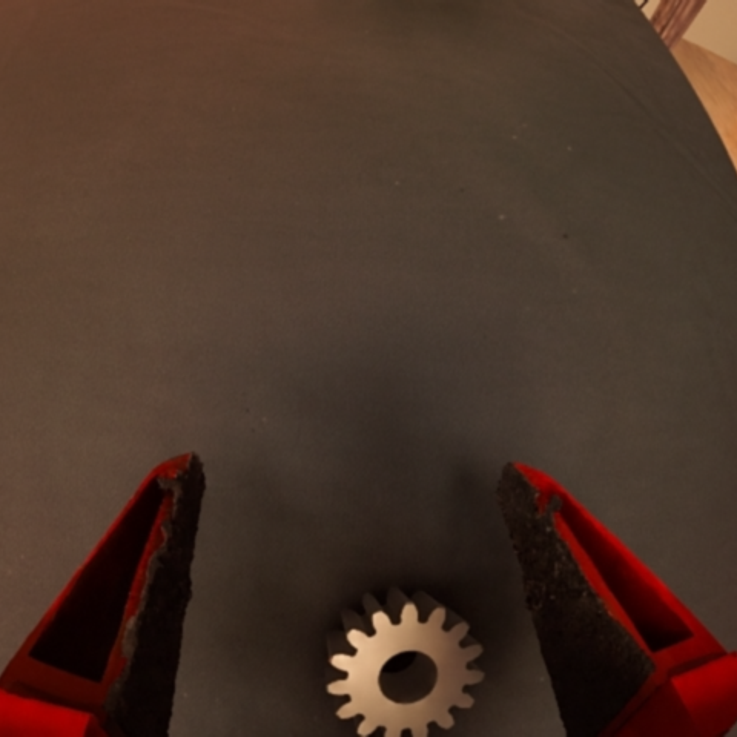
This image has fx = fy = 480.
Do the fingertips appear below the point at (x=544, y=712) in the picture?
No.
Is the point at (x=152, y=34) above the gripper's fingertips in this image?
Yes.
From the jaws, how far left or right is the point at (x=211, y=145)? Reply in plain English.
It comes to 5.2 centimetres to the left.
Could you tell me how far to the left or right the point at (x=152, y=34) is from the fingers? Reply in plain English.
9.7 centimetres to the left, roughly.
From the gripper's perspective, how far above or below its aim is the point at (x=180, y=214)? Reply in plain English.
Looks like 4.9 centimetres up.
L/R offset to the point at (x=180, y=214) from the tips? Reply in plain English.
Around 6.0 centimetres to the left.
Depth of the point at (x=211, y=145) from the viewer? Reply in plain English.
Roughly 17.9 centimetres from the viewpoint.
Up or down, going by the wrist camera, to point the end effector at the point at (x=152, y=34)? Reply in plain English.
Should be up.
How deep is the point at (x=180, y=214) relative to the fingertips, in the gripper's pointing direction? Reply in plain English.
Roughly 9.7 centimetres ahead of the tips.
